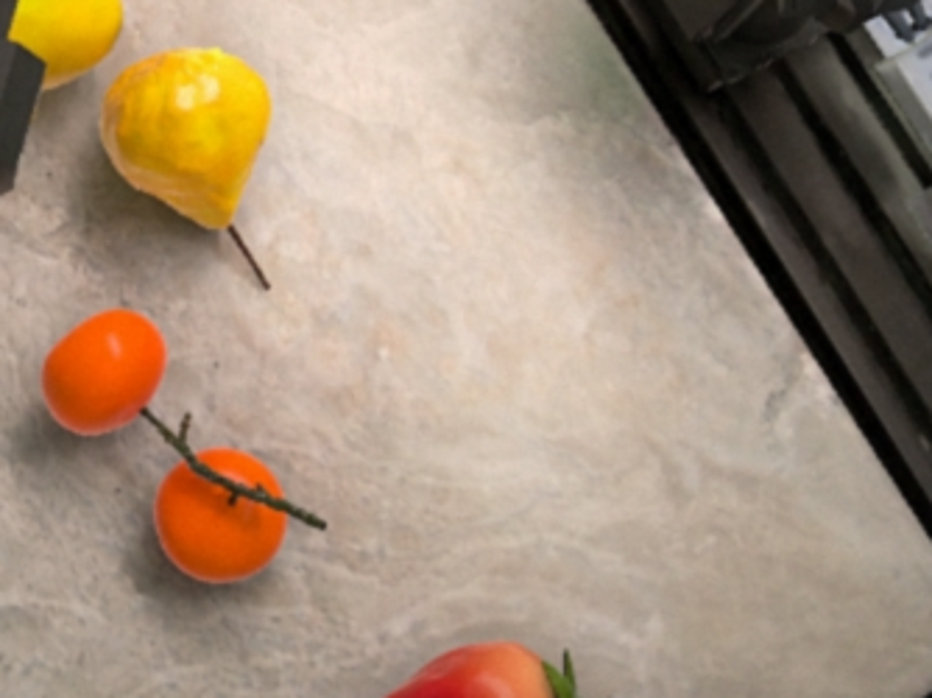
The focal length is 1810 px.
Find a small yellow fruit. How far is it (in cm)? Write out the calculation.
Position in the image: (216, 132)
Edge pixels: (117, 168), (253, 168)
Apparent size = 253 - 117 = 136 px
True size ~ 4.6 cm
Depth = focal length * true size / apparent size = 1810 * 4.6 / 136 = 61.2 cm
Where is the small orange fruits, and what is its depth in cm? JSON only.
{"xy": [230, 503], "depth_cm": 57.4}
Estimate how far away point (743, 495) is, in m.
0.642
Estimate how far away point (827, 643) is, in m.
0.629
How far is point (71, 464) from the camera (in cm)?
60.1
